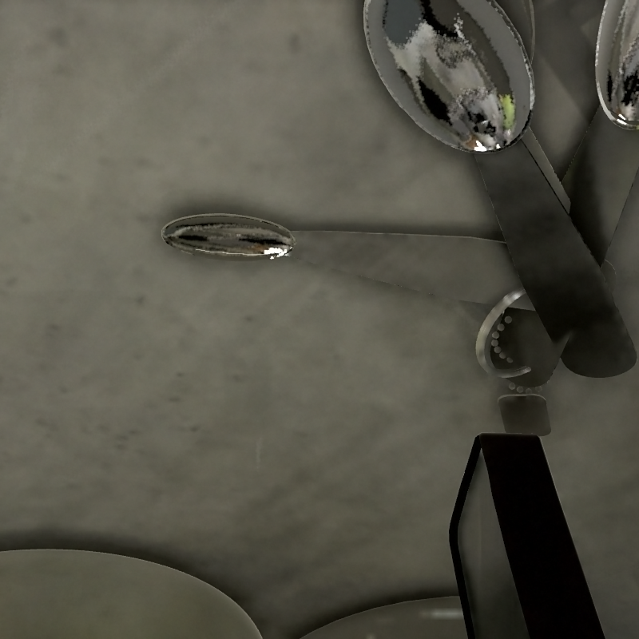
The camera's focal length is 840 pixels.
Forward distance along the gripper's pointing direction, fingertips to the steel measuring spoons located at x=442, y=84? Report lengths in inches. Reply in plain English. Depth-wise, along the approach, the steel measuring spoons located at x=442, y=84 lies in front of the fingers by 3.3 in.
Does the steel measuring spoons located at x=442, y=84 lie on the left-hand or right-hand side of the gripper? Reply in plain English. Aligning the TCP with the steel measuring spoons located at x=442, y=84 requires a shift to the right.
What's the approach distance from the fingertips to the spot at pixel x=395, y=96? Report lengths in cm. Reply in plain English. For the fingertips to be even with the spot at pixel x=395, y=96, the arm must advance 7.8 cm.
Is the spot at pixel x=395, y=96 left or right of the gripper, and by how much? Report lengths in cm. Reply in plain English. The off-center distance of the spot at pixel x=395, y=96 from the gripper centerline is 3.3 cm to the right.
